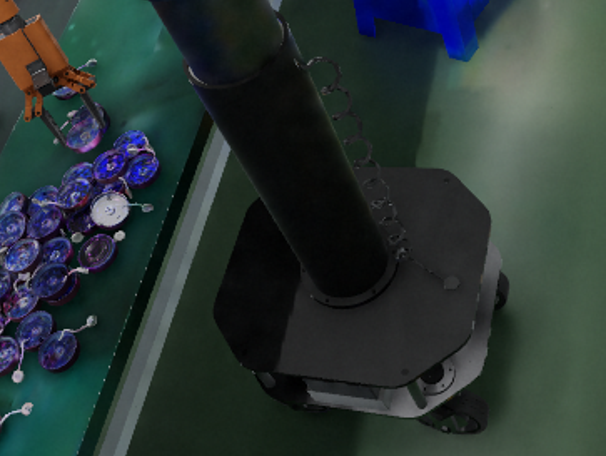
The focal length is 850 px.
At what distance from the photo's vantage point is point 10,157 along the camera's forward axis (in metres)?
1.470

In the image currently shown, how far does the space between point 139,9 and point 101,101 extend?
0.750 feet

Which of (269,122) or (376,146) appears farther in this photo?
(376,146)

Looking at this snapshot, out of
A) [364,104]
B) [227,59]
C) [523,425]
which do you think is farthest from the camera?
[364,104]

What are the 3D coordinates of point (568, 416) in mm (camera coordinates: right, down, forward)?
(537, 382, 1720)

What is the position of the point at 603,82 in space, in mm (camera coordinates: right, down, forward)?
(764, -369, 2162)

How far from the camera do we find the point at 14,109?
156.1cm

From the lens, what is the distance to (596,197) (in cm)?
198.2

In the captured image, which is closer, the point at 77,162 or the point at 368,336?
the point at 77,162

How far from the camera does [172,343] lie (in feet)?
7.009

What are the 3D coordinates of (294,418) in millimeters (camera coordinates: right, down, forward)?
(-19, 430, 1912)

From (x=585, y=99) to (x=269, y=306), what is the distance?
105.5 centimetres

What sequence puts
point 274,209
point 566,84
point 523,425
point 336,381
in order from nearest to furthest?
point 274,209 → point 336,381 → point 523,425 → point 566,84

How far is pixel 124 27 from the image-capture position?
5.175 feet

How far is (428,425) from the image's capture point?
5.787 ft

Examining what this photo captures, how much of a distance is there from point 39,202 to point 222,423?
0.838 m

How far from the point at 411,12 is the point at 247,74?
133.7 cm

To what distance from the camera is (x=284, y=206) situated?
4.385 ft

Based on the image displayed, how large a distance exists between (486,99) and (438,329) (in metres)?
0.967

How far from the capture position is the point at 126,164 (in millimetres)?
1331

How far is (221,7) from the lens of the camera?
1.031 meters

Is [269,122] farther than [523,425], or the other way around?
[523,425]

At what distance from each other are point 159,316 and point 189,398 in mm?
244
